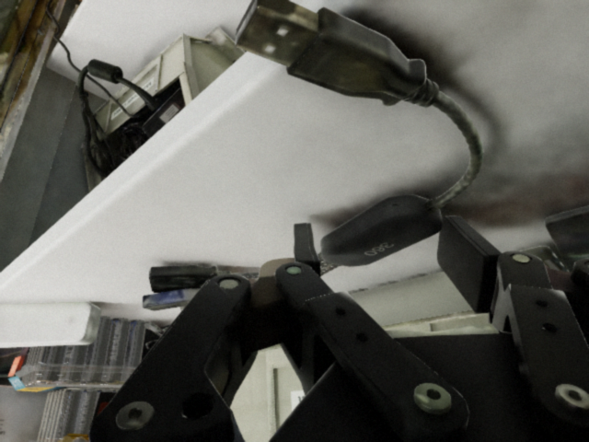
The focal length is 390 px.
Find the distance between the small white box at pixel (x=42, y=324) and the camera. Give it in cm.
Somewhere near 26.0 centimeters.
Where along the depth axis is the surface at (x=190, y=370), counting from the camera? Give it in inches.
Roughly 3.1 inches.
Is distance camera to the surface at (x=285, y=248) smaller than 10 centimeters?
No
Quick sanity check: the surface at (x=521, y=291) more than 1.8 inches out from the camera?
Yes
